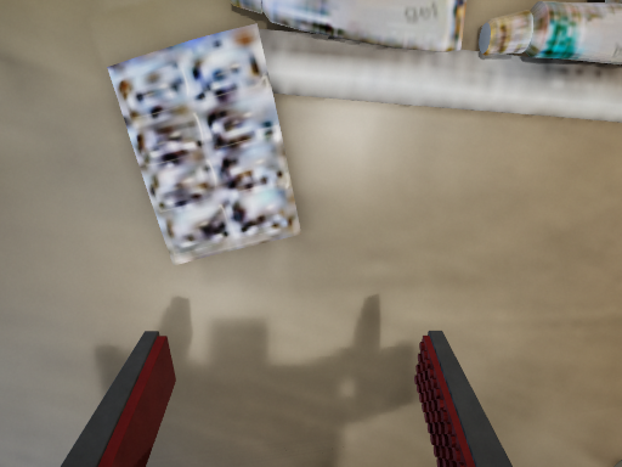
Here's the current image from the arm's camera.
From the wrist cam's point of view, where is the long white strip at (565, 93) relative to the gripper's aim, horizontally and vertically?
right 4.9 inches, up 2.8 inches
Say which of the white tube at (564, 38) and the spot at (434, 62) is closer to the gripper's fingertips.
the spot at (434, 62)
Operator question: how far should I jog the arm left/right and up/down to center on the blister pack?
left 1.8 inches, up 1.5 inches
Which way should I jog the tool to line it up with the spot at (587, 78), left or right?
right
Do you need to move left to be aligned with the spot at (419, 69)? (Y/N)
N
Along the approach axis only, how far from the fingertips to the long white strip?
3.2 inches
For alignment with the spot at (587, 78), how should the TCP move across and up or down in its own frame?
right 5.3 inches, up 3.0 inches
